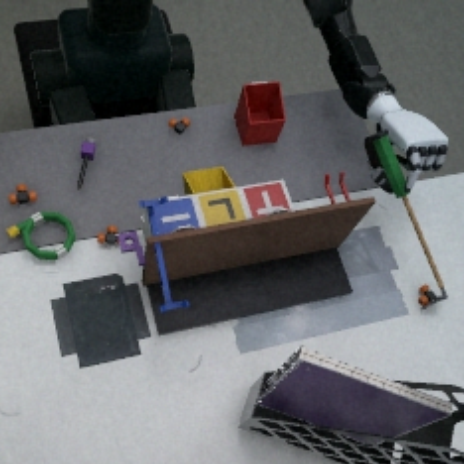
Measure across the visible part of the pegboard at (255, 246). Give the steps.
Actual size ≈ 37.2 cm
Endpoints: (143, 269), (354, 227)
Apparent size = √((354 - 143)² + (269 - 227)²) = 215 px
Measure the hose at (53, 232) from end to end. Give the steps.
Actual size ≈ 8.6 cm
Endpoints: (26, 248), (71, 223)
Apparent size = √((71 - 26)² + (248 - 223)²) = 51 px
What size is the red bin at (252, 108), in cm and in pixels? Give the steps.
Actual size ≈ 11.1 cm
Endpoints: (255, 83), (263, 142)
Apparent size = √((263 - 255)² + (142 - 83)²) = 60 px
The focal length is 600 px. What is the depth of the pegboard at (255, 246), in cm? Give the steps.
Distance from the camera = focal length × actual size / apparent size = 600 × 37.2 / 215 = 103.8 cm
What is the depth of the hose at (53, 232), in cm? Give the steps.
Distance from the camera = focal length × actual size / apparent size = 600 × 8.6 / 51 = 101.2 cm
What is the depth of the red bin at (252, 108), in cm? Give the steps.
Distance from the camera = focal length × actual size / apparent size = 600 × 11.1 / 60 = 111.0 cm
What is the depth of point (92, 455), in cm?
92.4
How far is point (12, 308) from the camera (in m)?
0.990
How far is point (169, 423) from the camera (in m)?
0.960
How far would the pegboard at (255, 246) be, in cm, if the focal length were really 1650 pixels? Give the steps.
Distance from the camera = focal length × actual size / apparent size = 1650 × 37.2 / 215 = 285.5 cm
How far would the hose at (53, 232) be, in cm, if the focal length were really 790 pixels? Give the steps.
Distance from the camera = focal length × actual size / apparent size = 790 × 8.6 / 51 = 133.2 cm
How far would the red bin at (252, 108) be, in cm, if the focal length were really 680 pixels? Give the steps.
Distance from the camera = focal length × actual size / apparent size = 680 × 11.1 / 60 = 125.8 cm
